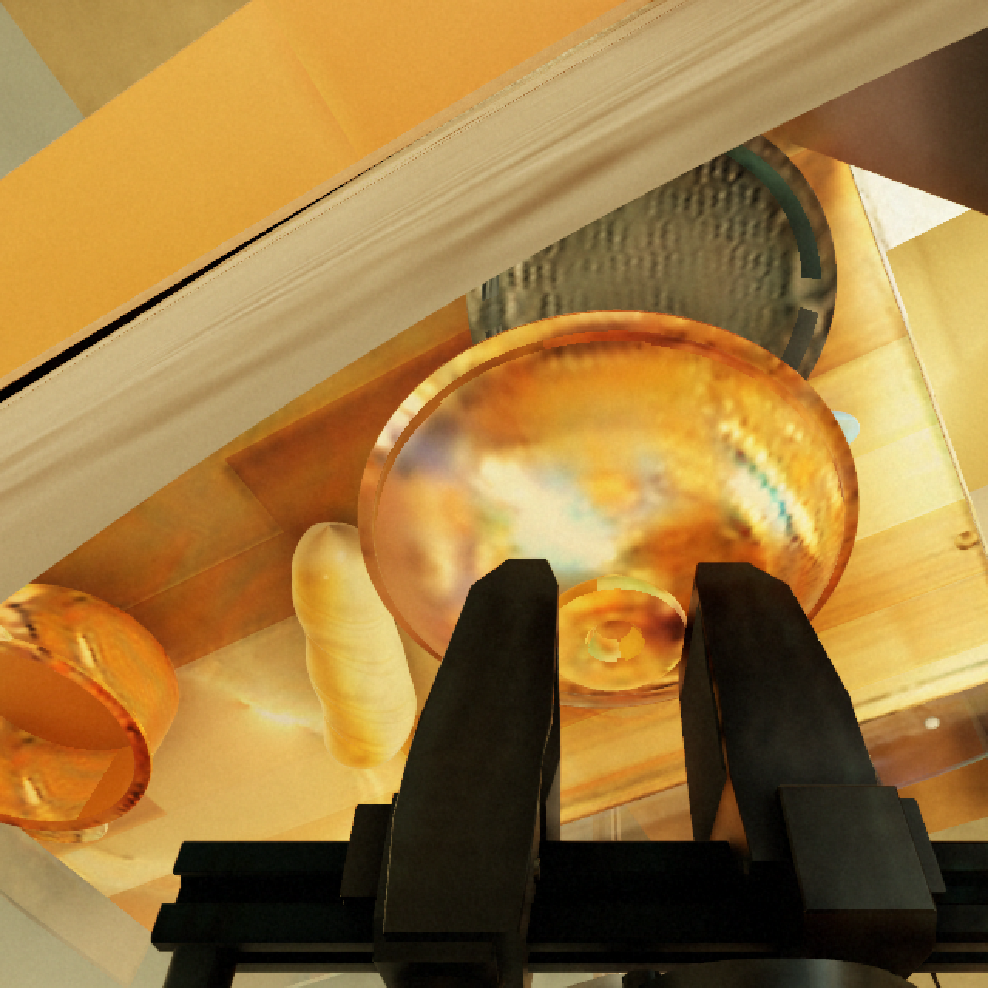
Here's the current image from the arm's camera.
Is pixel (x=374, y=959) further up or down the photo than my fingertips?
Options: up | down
down

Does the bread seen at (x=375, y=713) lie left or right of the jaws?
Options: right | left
left

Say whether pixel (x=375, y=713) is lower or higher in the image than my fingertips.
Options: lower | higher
lower

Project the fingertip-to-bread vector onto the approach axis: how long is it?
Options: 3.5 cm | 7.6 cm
7.6 cm

